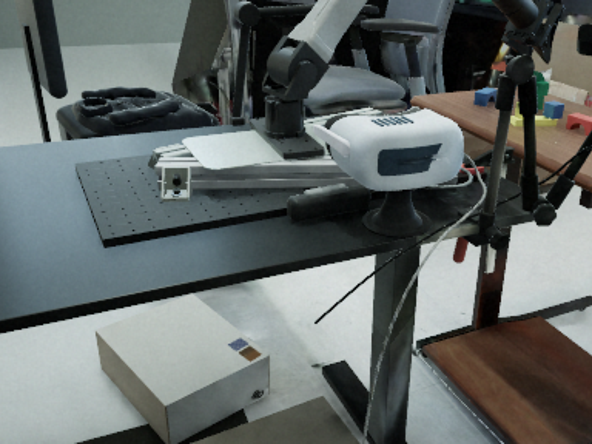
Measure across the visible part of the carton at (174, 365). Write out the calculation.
Physical span ~ 31.9 cm
Opposite edges: (123, 393), (240, 331)
Span in pixels = sqrt((240 - 123)**2 + (393 - 331)**2) = 132 px
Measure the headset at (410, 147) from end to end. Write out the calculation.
Physical span ~ 18.2 cm
Opposite edges: (330, 156), (463, 142)
Span in pixels = sqrt((463 - 330)**2 + (156 - 142)**2) = 134 px
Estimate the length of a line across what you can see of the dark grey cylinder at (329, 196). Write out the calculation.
Physical span ~ 4.2 cm
Opposite edges: (327, 186), (333, 215)
Span in pixels = sqrt((333 - 327)**2 + (215 - 186)**2) = 30 px
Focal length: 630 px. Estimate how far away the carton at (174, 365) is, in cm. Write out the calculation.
Depth = focal length * physical span / span in pixels = 630 * 31.9 / 132 = 152.2 cm
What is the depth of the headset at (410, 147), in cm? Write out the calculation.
Depth = focal length * physical span / span in pixels = 630 * 18.2 / 134 = 85.6 cm
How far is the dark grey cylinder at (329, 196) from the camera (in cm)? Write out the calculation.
Depth = focal length * physical span / span in pixels = 630 * 4.2 / 30 = 88.2 cm
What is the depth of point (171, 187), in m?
0.926
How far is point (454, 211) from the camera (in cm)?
94.2
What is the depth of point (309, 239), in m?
0.839
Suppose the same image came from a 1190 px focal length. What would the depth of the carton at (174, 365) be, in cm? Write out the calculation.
Depth = focal length * physical span / span in pixels = 1190 * 31.9 / 132 = 287.6 cm
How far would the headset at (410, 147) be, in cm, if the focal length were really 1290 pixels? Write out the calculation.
Depth = focal length * physical span / span in pixels = 1290 * 18.2 / 134 = 175.2 cm
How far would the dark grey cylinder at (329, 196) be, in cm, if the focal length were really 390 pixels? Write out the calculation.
Depth = focal length * physical span / span in pixels = 390 * 4.2 / 30 = 54.6 cm
